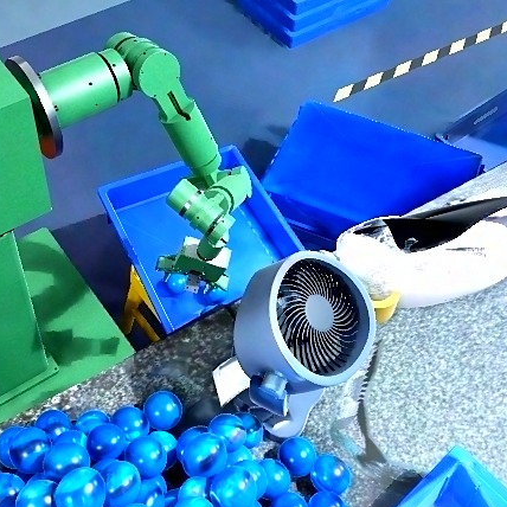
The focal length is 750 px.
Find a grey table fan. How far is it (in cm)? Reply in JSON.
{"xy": [322, 302], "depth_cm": 117.8}
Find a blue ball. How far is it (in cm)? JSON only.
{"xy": [165, 418], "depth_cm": 124.4}
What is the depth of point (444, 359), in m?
1.392
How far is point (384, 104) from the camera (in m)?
2.961
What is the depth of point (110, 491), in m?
1.079
